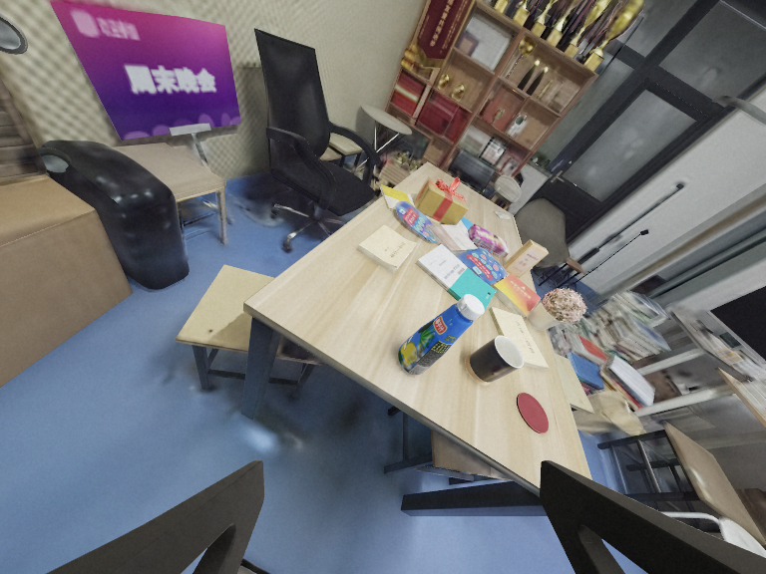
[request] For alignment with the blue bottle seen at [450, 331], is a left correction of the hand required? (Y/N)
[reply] N
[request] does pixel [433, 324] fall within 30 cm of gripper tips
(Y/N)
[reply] N
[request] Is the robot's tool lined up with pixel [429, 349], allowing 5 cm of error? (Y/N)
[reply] N
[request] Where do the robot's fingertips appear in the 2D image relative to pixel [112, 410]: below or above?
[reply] below
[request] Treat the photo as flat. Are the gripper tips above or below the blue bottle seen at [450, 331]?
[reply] below
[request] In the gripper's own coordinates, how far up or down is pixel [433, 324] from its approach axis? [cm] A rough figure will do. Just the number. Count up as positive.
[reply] -3
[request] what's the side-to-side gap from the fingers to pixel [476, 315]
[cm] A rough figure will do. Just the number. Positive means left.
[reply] -14
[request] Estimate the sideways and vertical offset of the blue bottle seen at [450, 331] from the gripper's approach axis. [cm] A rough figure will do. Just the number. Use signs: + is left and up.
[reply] [-11, -4]
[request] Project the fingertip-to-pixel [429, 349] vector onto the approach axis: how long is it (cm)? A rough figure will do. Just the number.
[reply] 36
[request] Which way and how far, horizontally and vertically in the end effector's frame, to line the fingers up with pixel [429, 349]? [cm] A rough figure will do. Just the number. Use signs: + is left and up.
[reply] [-8, -8]
